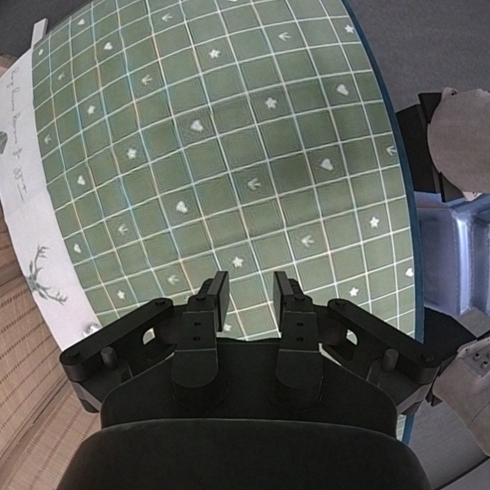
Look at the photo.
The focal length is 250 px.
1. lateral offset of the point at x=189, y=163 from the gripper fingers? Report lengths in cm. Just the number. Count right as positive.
-8.1
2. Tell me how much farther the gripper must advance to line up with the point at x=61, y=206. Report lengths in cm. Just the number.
18.0
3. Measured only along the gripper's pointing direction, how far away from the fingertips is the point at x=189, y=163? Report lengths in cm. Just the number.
18.0
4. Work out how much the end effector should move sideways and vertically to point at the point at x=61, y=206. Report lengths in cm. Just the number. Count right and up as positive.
-30.4, 4.9
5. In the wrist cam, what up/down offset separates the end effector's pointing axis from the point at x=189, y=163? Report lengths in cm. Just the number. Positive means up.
9.0
